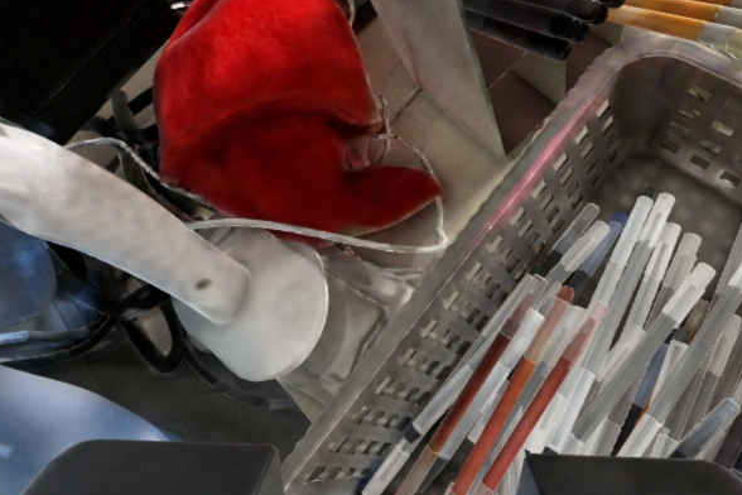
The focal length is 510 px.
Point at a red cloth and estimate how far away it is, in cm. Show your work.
Pixel: (282, 58)
Opposite edges: (159, 174), (364, 62)
Apparent size = √((364 - 159)² + (174 - 62)²) = 234 px
Actual size ≈ 13.0 cm
Distance from the camera = focal length × actual size / apparent size = 510 × 13.0 / 234 = 28.3 cm
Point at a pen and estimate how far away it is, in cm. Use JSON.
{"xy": [592, 376], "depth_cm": 24.4}
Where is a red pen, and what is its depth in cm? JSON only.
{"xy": [552, 322], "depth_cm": 24.6}
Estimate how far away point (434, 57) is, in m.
0.256
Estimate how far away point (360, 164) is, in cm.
32.9
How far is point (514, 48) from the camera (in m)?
0.244
